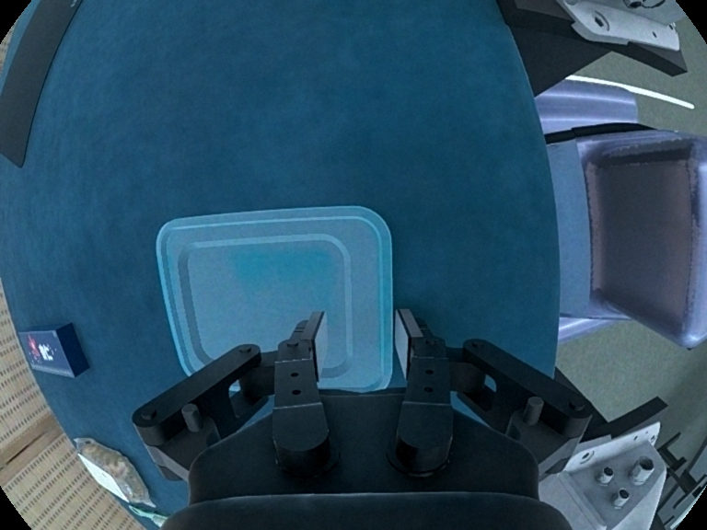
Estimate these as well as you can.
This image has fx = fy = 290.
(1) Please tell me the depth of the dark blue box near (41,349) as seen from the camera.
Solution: Roughly 18 cm.
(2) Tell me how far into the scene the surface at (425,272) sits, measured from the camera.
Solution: Roughly 15 cm.
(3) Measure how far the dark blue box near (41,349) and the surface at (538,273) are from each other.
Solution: Roughly 48 cm.
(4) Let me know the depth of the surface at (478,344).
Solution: Roughly 10 cm.
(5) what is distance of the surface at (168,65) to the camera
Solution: Roughly 14 cm.
